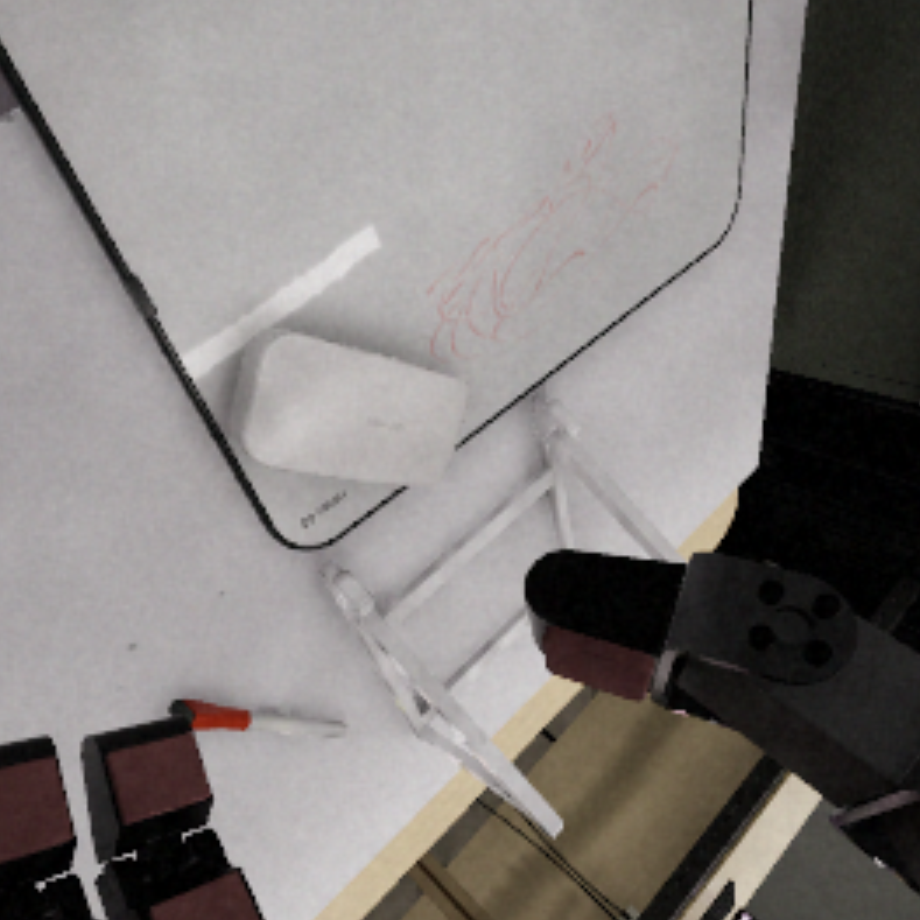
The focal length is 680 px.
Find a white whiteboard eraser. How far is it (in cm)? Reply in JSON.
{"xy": [313, 404], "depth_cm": 28.0}
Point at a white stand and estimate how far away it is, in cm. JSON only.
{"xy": [550, 432], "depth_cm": 42.6}
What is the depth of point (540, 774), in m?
1.837
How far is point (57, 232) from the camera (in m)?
0.227
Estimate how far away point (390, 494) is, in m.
0.369
